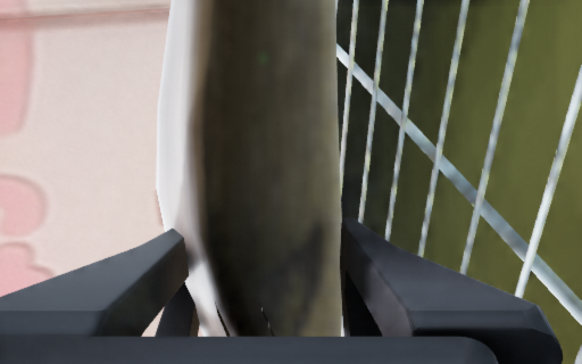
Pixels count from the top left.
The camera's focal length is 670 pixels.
> Depth check: which is nearer the camera, the silver wire rack at 475,199 or the spot at 551,338?
The spot at 551,338 is nearer the lens.
> Which is nearer in depth, the spot at 374,92 or the spot at 304,16?
Going with the spot at 304,16.
> Give me the depth of the spot at 360,11. In mm, please.
I'd estimate 301 millimetres.
